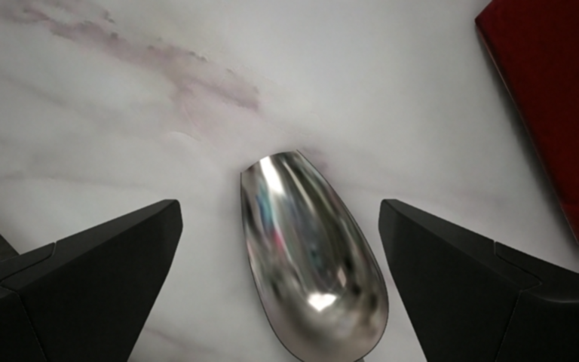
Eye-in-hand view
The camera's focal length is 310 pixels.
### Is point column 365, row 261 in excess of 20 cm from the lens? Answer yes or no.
yes

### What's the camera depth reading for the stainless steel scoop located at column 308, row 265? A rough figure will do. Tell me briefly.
29 cm or so.

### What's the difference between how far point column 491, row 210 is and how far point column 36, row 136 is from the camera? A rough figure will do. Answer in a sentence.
It's 5 cm farther away.

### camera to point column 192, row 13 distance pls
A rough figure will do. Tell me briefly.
Maybe 30 cm.

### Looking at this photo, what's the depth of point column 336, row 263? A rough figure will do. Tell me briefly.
29 cm, roughly.

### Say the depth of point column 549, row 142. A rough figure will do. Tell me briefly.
30 cm.

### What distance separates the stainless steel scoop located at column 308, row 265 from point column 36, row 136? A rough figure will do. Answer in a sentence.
It comes to 27 cm.

